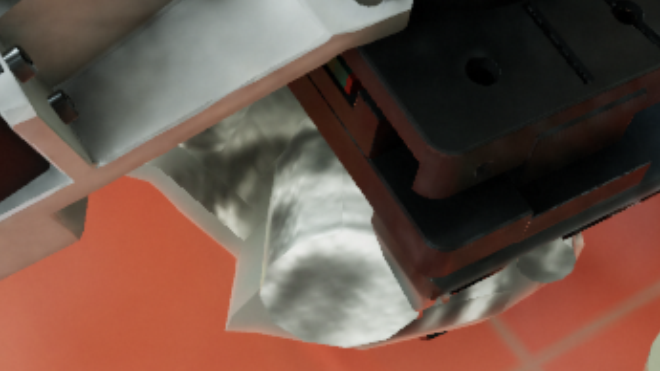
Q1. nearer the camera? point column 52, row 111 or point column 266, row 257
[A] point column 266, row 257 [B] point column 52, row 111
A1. [B] point column 52, row 111

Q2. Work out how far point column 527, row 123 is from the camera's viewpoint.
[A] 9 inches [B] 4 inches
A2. [A] 9 inches

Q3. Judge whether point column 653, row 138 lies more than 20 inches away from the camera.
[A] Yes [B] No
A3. [B] No

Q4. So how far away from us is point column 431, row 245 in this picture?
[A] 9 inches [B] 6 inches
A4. [A] 9 inches

